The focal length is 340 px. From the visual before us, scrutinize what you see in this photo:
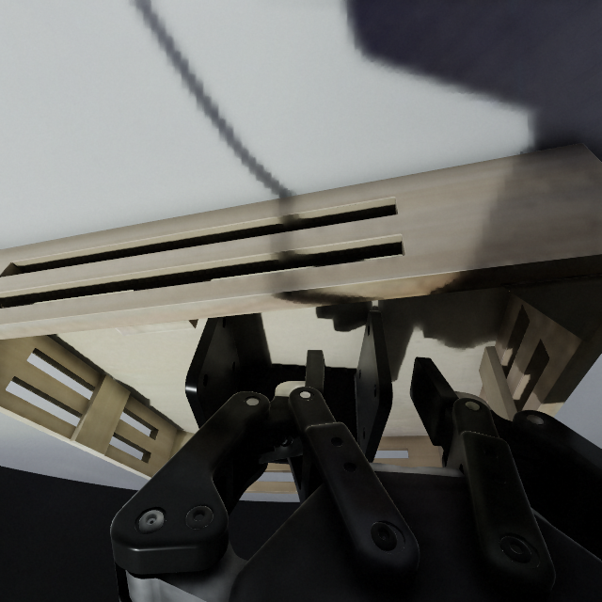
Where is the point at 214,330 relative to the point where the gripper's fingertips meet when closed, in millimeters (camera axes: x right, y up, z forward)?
(-75, 18, 2)

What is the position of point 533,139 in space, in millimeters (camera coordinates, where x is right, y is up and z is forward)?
(78, 54, 115)

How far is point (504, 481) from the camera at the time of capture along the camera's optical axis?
0.083 m

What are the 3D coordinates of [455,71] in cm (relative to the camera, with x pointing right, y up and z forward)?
(4.6, 6.8, 10.2)

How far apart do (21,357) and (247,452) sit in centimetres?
18.3

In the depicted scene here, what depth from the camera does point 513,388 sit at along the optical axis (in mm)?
181

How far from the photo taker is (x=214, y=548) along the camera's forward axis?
7.1 centimetres

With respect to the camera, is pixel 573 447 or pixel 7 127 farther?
pixel 7 127

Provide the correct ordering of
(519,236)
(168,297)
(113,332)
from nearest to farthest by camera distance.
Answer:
(519,236) < (168,297) < (113,332)

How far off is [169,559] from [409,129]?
13.4 centimetres

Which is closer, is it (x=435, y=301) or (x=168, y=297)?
(x=168, y=297)

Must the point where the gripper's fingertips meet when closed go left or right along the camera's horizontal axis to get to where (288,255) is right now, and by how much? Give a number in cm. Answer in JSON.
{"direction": "left", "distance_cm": 3.6}

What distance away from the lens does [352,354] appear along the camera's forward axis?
0.223m

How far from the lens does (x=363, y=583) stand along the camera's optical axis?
0.064 m

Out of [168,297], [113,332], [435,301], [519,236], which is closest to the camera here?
[519,236]

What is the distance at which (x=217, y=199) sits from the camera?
14.2cm

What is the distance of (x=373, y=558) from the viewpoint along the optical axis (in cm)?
6.3

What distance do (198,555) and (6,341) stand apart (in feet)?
0.684

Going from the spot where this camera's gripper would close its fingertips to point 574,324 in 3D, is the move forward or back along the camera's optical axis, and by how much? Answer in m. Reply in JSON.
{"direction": "back", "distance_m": 0.063}

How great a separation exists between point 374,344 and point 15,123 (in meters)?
0.166

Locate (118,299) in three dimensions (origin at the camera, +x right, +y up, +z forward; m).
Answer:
(-0.064, 0.001, 0.122)

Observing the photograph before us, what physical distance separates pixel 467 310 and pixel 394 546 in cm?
14.3

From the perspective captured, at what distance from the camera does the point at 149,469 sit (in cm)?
31.0

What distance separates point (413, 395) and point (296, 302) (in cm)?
8.9

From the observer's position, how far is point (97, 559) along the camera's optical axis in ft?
2.636

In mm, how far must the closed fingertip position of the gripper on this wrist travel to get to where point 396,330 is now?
42

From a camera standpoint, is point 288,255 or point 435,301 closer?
point 288,255
